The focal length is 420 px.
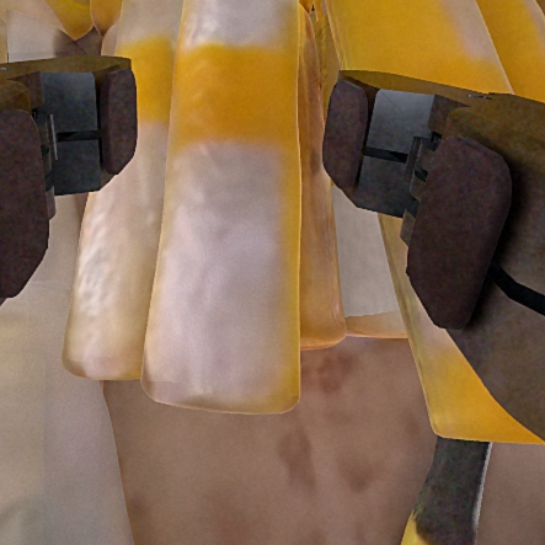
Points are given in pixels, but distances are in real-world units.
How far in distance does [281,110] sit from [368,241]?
10.3 cm

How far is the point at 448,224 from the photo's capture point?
2.83 inches

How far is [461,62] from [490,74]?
1.3cm

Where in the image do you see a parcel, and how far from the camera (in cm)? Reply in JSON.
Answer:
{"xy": [225, 233], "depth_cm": 15.8}

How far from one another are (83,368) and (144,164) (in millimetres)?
100

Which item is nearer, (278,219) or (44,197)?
(44,197)

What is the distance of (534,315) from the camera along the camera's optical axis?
6.0 centimetres

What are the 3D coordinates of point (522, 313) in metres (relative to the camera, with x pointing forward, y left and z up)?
(0.061, -0.032, -0.004)

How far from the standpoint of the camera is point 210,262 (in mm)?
155

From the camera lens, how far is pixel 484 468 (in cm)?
29.2

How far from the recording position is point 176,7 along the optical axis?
22.2 cm

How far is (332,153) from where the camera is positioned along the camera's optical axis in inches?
5.19

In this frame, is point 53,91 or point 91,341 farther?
point 91,341

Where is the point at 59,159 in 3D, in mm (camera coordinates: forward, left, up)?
(101, 57, 30)

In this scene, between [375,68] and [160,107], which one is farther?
[160,107]

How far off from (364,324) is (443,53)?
139 millimetres

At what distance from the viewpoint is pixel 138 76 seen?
8.40 inches

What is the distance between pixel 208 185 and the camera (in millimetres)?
159
